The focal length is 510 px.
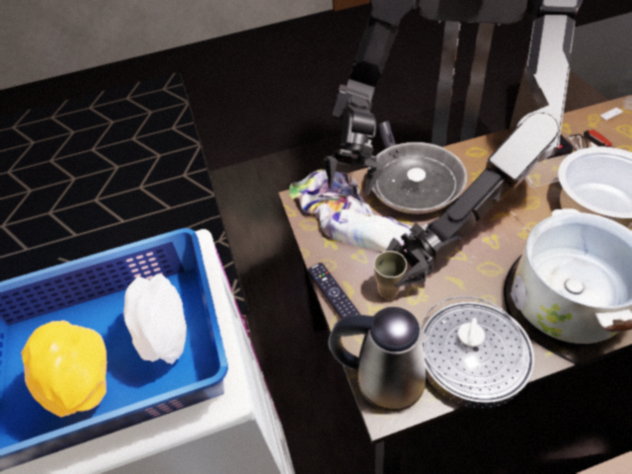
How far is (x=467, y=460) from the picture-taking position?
5.580ft

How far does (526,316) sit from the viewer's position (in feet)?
3.760

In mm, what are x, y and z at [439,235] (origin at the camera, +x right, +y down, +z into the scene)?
(299, -4, 1235)

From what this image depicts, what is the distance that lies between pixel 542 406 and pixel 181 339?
1496 mm

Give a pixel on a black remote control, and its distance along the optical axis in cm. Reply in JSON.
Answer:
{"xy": [332, 293], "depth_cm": 127.3}

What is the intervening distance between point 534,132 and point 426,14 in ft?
1.421

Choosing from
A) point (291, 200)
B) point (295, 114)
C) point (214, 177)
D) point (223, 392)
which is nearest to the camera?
point (223, 392)

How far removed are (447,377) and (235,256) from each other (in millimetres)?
1446

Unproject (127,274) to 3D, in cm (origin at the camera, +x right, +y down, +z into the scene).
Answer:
(-32.4, 6.4, 88.1)

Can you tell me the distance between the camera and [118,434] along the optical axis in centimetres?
73.6

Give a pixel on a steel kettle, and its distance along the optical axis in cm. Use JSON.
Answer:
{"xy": [392, 368], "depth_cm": 97.2}

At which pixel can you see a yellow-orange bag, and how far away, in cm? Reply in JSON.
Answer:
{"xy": [61, 355], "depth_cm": 68.1}

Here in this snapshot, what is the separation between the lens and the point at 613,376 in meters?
1.841

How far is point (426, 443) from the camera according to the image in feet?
5.730

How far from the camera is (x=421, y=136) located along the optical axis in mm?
2782

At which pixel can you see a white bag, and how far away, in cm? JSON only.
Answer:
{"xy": [145, 313], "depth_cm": 72.2}

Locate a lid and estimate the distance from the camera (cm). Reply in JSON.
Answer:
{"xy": [458, 334], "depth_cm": 111.5}

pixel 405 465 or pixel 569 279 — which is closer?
pixel 569 279

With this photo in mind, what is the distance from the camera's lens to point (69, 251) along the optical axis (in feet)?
7.884

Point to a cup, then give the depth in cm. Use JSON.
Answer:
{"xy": [394, 261], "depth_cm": 124.1}

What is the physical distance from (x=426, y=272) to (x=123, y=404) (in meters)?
0.715

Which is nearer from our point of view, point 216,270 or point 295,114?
point 216,270

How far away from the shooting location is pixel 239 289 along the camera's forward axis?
2177 millimetres
